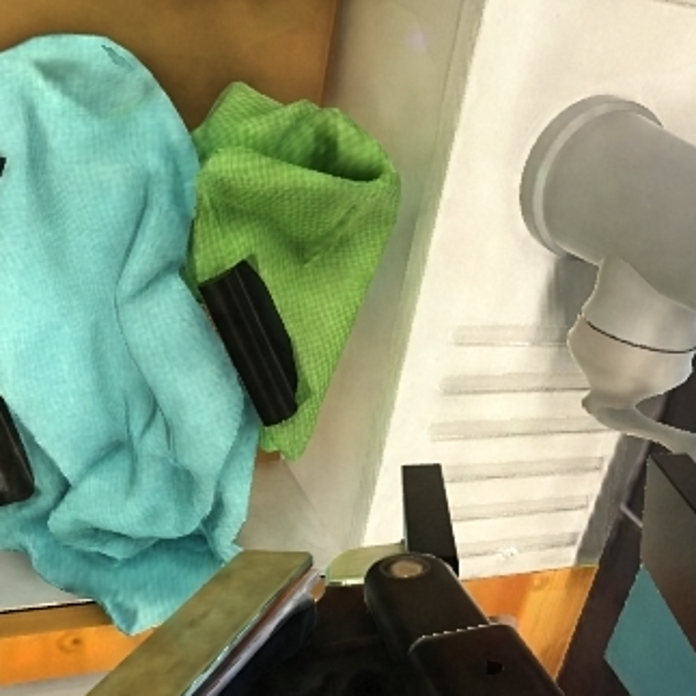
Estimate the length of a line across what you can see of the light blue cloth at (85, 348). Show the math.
True span ~ 18.7 cm
Edges: (15, 45), (150, 628)
Apparent span = sqrt((150 - 15)**2 + (628 - 45)**2) = 598 px
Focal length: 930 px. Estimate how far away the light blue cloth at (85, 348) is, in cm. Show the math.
Distance from the camera = focal length * true span / apparent span = 930 * 18.7 / 598 = 29.1 cm
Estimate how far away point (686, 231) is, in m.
0.234
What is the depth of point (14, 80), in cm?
28.2
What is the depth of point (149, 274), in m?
0.281
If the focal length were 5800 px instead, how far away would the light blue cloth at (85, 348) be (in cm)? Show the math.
Distance from the camera = focal length * true span / apparent span = 5800 * 18.7 / 598 = 181.4 cm
